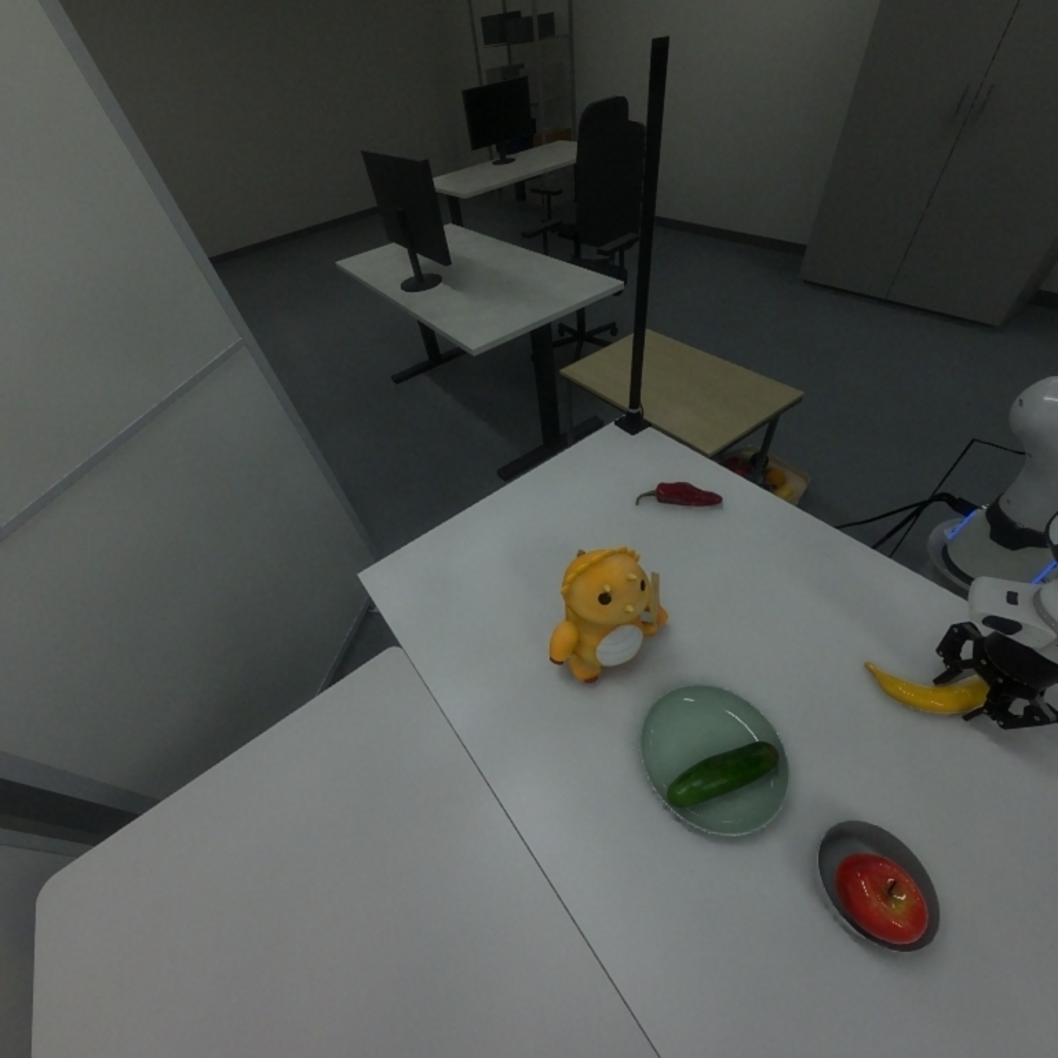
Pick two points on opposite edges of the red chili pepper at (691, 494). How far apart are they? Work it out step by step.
Physical span ~ 15.8 cm
Edges: (642, 493), (718, 495)
Apparent span = sqrt((718 - 642)**2 + (495 - 493)**2) = 76 px
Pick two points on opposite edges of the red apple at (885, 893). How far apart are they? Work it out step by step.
Physical span ~ 7.7 cm
Edges: (856, 922), (906, 873)
Apparent span = sqrt((906 - 856)**2 + (922 - 873)**2) = 70 px
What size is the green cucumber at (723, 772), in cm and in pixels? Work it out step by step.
Physical span ~ 16.4 cm
Edges: (666, 794), (778, 753)
Apparent span = sqrt((778 - 666)**2 + (794 - 753)**2) = 119 px
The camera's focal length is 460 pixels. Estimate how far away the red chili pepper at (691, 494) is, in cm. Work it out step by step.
Depth = focal length * physical span / apparent span = 460 * 15.8 / 76 = 95.6 cm
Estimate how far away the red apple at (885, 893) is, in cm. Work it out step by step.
Depth = focal length * physical span / apparent span = 460 * 7.7 / 70 = 50.6 cm
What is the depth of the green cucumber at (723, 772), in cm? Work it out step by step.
Depth = focal length * physical span / apparent span = 460 * 16.4 / 119 = 63.4 cm
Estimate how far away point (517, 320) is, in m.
1.774
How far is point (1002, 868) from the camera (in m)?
0.548
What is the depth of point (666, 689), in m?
0.736
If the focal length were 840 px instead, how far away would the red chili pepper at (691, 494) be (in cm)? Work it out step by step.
Depth = focal length * physical span / apparent span = 840 * 15.8 / 76 = 174.6 cm
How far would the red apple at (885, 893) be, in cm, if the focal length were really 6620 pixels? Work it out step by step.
Depth = focal length * physical span / apparent span = 6620 * 7.7 / 70 = 728.2 cm
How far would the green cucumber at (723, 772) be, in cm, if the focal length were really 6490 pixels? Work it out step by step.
Depth = focal length * physical span / apparent span = 6490 * 16.4 / 119 = 894.4 cm
